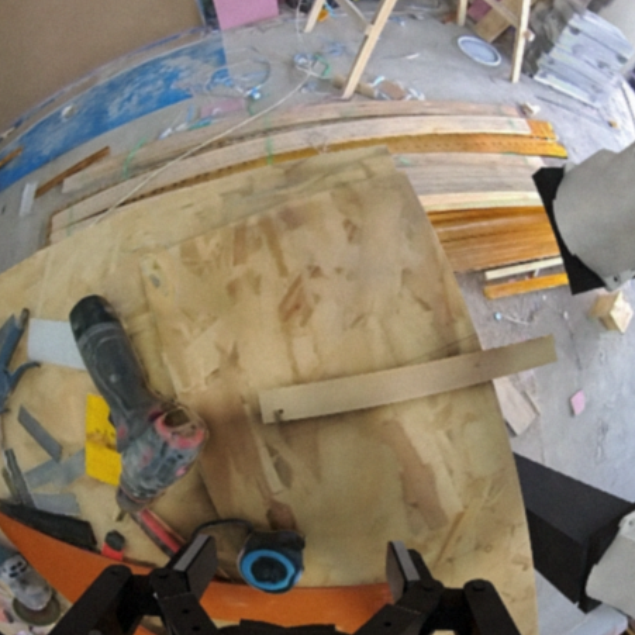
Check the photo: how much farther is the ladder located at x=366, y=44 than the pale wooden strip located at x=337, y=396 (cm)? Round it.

The depth offset of the ladder located at x=366, y=44 relative to the pale wooden strip located at x=337, y=396 is 70 cm.

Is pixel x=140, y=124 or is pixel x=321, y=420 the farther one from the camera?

Given pixel x=140, y=124 and pixel x=321, y=420, the farther one from the lens is pixel x=140, y=124.

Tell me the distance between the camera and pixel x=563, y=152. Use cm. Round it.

Along the camera's viewing axis, pixel x=563, y=152 is 123 cm out.

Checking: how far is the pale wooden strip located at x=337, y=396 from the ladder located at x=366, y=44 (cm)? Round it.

Measured point to point, the pale wooden strip located at x=337, y=396 and the ladder located at x=366, y=44 are 138 cm apart.

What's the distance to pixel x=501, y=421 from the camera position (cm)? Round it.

From where the picture was taken, pixel x=501, y=421 is about 29 cm away.

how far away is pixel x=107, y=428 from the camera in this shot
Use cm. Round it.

Pixel x=107, y=428 appears at a camera distance of 30 cm.

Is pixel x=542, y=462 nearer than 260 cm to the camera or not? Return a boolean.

true

